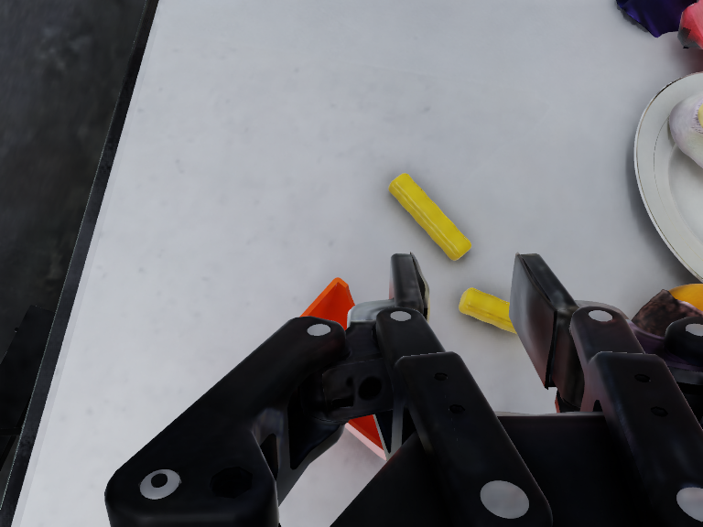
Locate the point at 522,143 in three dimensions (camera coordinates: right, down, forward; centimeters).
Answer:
(9.9, -7.0, 33.2)

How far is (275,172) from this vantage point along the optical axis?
0.300 meters

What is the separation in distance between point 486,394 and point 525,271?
0.464 feet

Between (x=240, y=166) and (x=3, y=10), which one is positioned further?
(x=3, y=10)

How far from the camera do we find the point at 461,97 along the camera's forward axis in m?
0.335

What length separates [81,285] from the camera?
0.869 ft

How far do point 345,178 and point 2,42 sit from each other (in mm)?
1276

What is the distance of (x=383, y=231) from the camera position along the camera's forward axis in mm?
300

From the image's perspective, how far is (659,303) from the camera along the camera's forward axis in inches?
11.09

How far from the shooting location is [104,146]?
35.2 centimetres

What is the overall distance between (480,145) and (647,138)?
0.309 ft

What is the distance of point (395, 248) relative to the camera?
298 mm

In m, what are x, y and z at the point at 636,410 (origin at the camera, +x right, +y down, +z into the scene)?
(0.045, 0.023, 0.090)

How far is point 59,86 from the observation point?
123.3 centimetres

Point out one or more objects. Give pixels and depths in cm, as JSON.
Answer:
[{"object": "yellow toy fry", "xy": [434, 223], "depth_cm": 29.4}]

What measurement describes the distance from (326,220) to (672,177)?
20.8 centimetres

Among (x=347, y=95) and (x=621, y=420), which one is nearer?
(x=621, y=420)

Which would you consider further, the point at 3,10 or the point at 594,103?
the point at 3,10
